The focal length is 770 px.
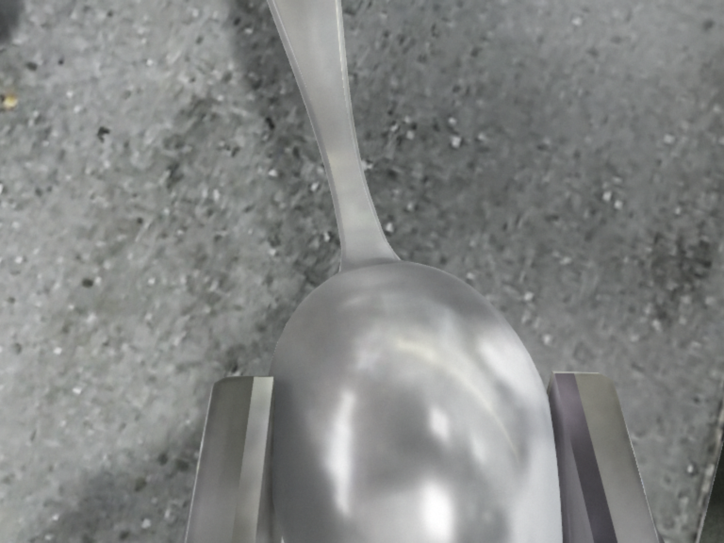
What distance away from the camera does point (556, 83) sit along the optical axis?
0.730 ft

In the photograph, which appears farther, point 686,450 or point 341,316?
point 686,450

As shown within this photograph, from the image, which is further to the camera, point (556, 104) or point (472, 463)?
point (556, 104)

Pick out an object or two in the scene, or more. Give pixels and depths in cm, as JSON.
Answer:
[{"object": "spoon", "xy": [446, 443], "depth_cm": 8.3}]

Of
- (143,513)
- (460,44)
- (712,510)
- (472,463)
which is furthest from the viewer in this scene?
(712,510)

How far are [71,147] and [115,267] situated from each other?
0.037m

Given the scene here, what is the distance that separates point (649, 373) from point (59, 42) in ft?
0.625

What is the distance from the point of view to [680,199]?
0.217 m

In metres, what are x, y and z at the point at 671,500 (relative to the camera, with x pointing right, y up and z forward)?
(0.082, -0.060, 0.204)

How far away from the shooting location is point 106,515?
204mm

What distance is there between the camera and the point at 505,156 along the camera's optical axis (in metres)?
0.219

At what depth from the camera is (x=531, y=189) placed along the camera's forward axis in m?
0.217

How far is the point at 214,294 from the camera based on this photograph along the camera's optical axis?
213 mm

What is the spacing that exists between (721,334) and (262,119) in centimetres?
14.1

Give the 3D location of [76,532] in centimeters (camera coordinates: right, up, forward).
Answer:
(-7.5, -6.8, 20.3)

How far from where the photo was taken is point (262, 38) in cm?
22.4

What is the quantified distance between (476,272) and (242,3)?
0.104 meters

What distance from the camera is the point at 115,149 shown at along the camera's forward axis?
8.63 inches
